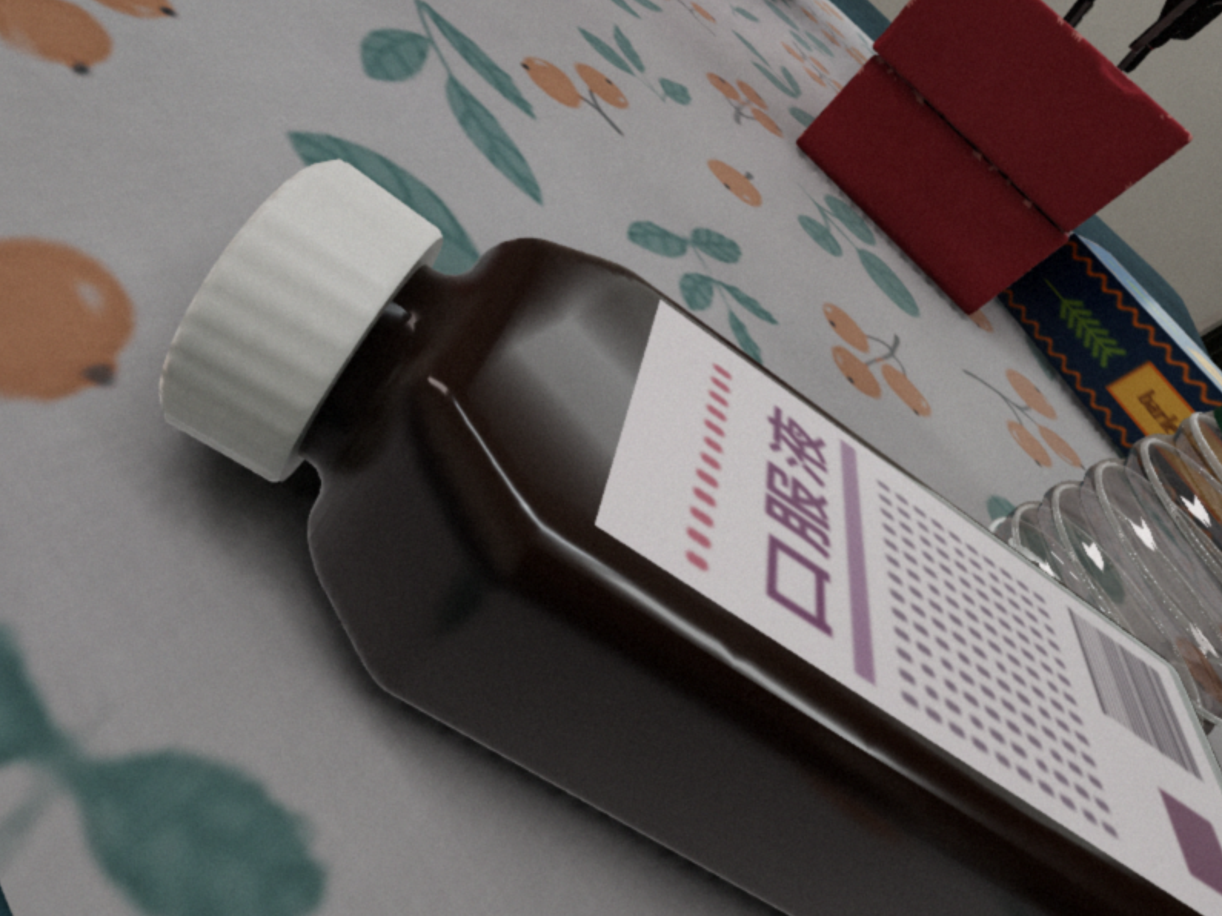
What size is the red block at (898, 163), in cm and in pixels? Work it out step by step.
Actual size ~ 11.4 cm
Edges: (831, 100), (1020, 276)
Apparent size = sqrt((1020 - 831)**2 + (276 - 100)**2) = 258 px
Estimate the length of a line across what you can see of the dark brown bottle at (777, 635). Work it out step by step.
Actual size ~ 6.4 cm
Edges: (636, 830), (900, 467)
Apparent size = sqrt((900 - 636)**2 + (830 - 467)**2) = 449 px
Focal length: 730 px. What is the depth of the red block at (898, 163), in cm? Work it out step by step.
Depth = focal length * actual size / apparent size = 730 * 11.4 / 258 = 32.3 cm
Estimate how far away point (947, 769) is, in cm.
7.8
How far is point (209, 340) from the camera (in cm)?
7.5
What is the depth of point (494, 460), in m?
0.070
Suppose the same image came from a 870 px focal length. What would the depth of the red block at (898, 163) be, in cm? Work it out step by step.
Depth = focal length * actual size / apparent size = 870 * 11.4 / 258 = 38.4 cm
